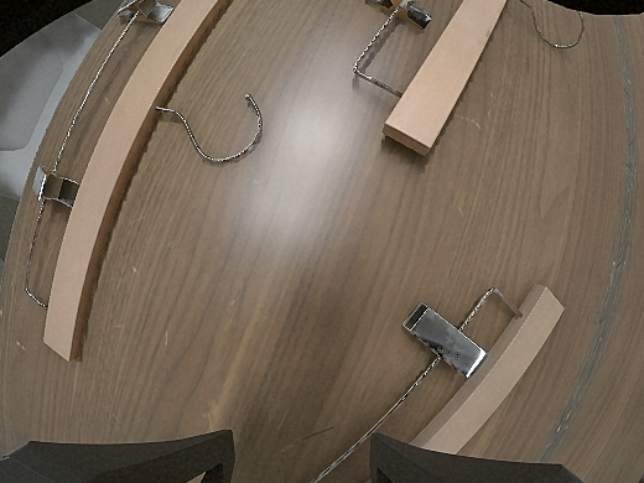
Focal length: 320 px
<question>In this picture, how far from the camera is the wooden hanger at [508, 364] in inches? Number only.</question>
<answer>6.4</answer>
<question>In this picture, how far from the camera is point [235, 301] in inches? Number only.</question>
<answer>6.8</answer>
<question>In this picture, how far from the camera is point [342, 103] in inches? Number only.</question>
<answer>7.0</answer>
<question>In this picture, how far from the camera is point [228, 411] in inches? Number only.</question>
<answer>6.7</answer>
